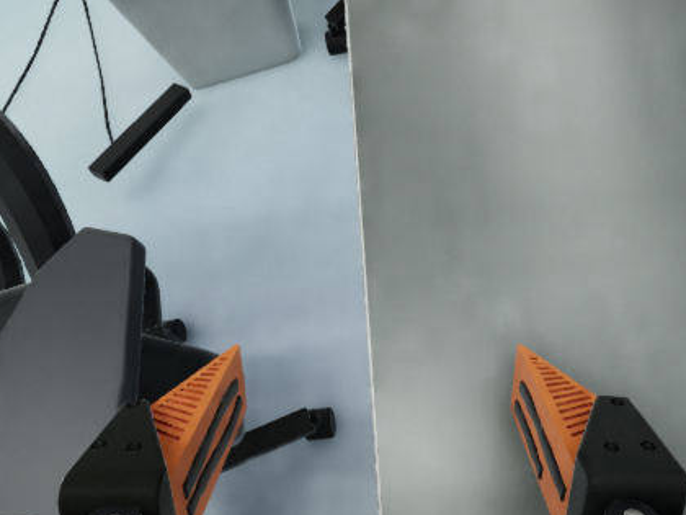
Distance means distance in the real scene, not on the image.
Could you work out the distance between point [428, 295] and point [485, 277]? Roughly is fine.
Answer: 2 centimeters
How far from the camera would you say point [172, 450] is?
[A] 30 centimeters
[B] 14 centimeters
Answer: B
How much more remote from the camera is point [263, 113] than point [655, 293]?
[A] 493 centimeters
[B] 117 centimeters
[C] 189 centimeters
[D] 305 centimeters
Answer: B
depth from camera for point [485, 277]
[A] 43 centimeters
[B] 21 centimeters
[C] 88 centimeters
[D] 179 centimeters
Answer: B
